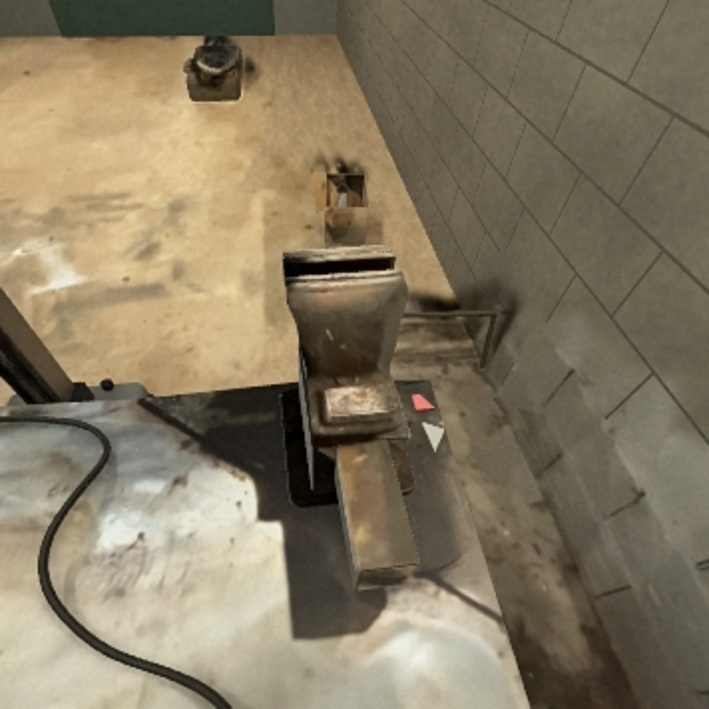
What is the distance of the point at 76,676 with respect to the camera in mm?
238

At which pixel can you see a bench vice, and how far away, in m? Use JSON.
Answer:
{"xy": [337, 357], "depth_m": 0.329}

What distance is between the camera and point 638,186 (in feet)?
3.740

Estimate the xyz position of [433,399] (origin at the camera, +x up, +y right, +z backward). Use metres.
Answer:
(-0.069, 0.081, -0.469)

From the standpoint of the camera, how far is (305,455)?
383 mm

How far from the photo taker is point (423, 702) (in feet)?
0.846

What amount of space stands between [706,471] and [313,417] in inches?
39.49

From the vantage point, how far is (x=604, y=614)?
113.6cm

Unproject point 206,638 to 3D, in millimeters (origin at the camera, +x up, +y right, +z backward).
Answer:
(-233, -122, -267)

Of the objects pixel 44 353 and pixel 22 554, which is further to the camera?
pixel 44 353

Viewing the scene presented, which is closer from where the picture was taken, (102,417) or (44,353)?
(102,417)

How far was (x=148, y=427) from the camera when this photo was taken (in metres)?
0.401

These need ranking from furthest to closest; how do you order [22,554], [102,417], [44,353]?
[44,353], [102,417], [22,554]

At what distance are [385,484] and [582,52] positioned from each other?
1524 mm

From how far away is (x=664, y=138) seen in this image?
1.081 metres

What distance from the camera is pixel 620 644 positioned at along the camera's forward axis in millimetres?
1075

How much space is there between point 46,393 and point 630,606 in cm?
175.8

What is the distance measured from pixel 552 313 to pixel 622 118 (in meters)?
0.520
